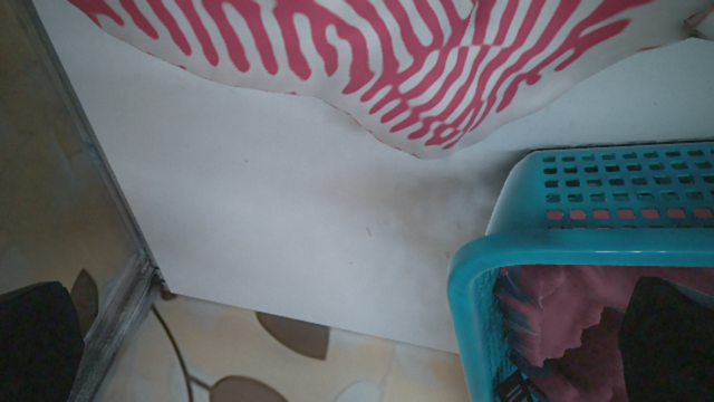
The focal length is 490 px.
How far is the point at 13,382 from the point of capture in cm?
7.0

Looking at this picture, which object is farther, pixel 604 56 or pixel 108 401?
pixel 108 401

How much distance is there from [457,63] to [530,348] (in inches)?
9.34

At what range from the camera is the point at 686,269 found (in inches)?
11.97

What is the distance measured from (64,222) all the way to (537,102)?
1.484 ft

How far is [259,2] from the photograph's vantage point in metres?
0.152

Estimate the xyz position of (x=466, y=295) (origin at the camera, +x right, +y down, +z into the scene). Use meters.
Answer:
(0.056, 0.048, 0.248)

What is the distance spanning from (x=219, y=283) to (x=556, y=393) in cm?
34.9

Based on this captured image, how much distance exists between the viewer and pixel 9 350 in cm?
6.6

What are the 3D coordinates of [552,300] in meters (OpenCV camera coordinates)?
(0.137, 0.070, 0.340)

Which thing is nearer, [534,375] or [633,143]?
[633,143]

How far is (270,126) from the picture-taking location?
0.337m

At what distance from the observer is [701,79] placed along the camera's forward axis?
0.252 meters

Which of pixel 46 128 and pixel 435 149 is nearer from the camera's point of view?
pixel 435 149

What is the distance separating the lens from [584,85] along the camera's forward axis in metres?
0.268

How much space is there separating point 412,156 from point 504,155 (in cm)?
6.1

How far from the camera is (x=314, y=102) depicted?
0.313 m
